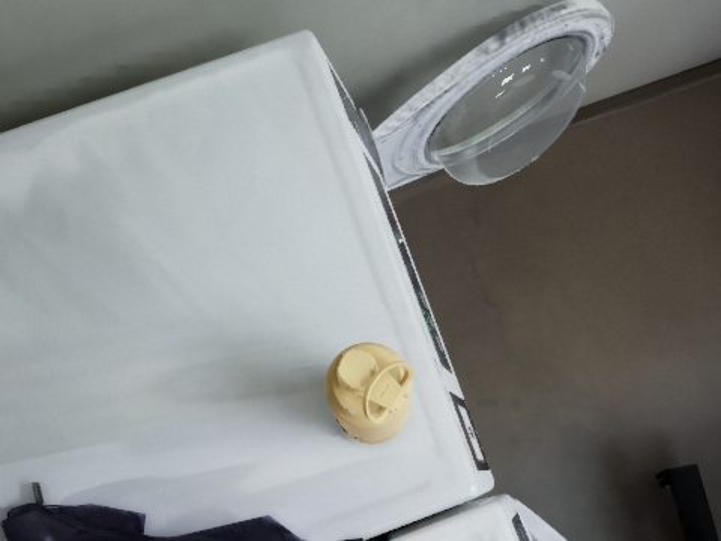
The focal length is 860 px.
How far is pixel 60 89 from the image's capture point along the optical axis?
143.1 centimetres

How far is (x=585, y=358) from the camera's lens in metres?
2.230

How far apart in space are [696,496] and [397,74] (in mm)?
1201

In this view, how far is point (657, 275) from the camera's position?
228.3cm

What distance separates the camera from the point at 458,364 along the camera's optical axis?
224.0cm

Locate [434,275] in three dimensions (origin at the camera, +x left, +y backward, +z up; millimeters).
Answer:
(-200, -2308, -14)

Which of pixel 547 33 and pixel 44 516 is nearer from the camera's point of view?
pixel 44 516

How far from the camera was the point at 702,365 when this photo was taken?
7.260 feet

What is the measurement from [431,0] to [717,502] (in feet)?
4.634

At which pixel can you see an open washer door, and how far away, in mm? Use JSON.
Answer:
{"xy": [529, 69], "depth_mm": 1625}

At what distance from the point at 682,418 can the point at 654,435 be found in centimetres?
8.6

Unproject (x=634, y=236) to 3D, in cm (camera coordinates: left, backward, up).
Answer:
(-73.8, -231.5, 9.1)

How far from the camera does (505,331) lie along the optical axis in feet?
7.410

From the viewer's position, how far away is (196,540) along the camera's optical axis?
3.351 ft

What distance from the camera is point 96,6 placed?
1272 millimetres

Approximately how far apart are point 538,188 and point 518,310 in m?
0.350

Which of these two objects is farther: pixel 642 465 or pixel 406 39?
pixel 642 465

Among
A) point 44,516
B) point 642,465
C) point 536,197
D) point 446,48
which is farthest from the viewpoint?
point 536,197
